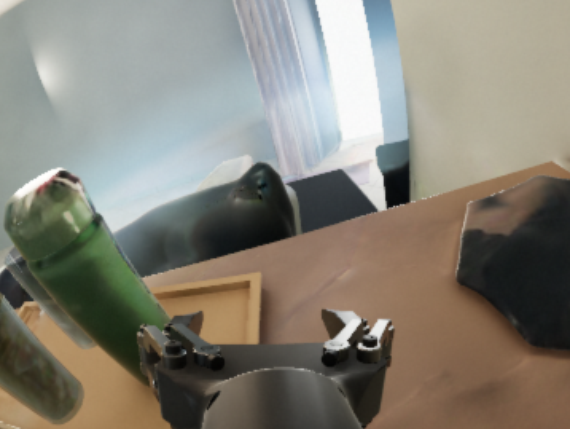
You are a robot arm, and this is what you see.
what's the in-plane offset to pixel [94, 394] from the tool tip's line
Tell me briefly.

Needs 0.175 m to the left and 0.113 m down to point at pixel [94, 394].

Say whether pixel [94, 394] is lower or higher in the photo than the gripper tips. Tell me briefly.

Pixel [94, 394] is lower in the photo.

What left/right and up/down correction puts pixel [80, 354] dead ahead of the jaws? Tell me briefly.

0.218 m to the left and 0.093 m down should do it.

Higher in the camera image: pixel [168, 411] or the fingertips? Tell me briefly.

In the camera image, the fingertips appear higher than pixel [168, 411].

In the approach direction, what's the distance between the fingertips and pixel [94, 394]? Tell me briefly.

Still 0.046 m.

